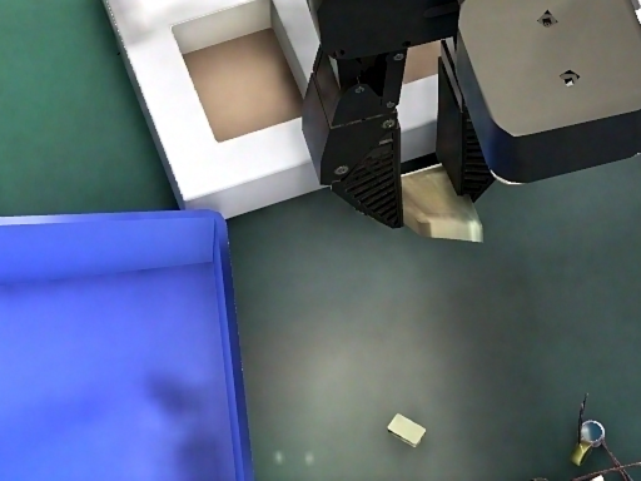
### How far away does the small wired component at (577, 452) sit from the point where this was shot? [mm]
868 mm

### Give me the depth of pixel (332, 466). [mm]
879 mm

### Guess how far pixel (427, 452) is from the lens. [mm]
880 mm

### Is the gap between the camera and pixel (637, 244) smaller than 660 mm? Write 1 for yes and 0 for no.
0

